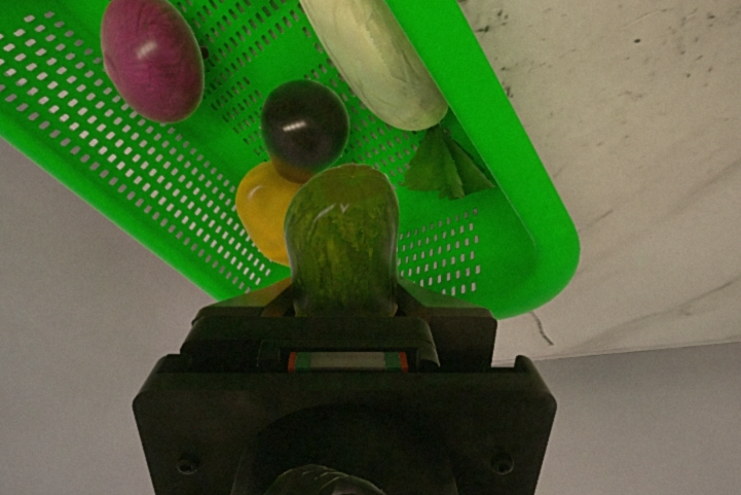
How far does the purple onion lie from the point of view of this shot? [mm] 236
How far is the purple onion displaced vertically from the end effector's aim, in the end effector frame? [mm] up 98
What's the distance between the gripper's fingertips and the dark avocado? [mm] 108
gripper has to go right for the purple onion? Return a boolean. False
